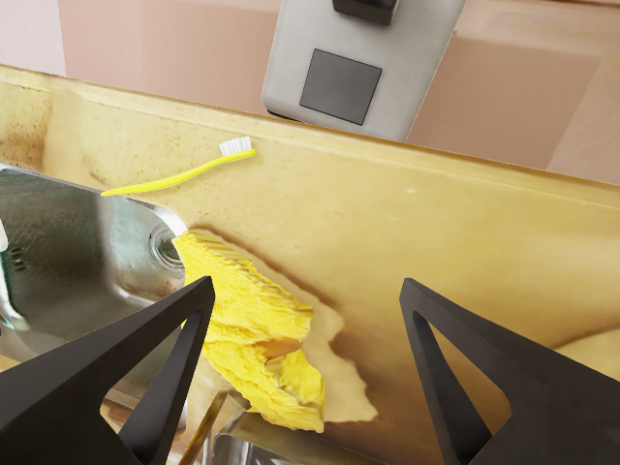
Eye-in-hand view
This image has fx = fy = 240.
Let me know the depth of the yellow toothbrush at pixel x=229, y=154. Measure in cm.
It's about 20.5 cm away.

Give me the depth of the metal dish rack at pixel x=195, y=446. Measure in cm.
It's about 25.1 cm away.

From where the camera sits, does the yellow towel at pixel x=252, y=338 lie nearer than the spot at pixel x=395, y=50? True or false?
True

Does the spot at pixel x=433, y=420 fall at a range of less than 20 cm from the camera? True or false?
True

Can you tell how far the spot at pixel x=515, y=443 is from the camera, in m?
It's about 0.055 m away.

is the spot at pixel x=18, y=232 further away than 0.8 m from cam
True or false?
False

